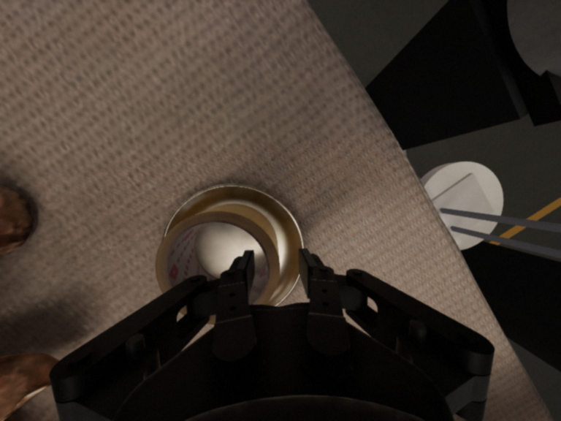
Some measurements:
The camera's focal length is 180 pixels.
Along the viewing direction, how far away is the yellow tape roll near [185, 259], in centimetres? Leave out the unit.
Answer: 16.6
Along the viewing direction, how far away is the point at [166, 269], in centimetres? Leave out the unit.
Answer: 13.8
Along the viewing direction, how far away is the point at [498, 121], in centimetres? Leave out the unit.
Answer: 20.7
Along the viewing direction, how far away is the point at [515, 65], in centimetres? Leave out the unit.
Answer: 17.9
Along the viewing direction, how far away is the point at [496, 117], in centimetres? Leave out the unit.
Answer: 20.7
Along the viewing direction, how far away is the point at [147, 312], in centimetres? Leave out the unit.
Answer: 7.6
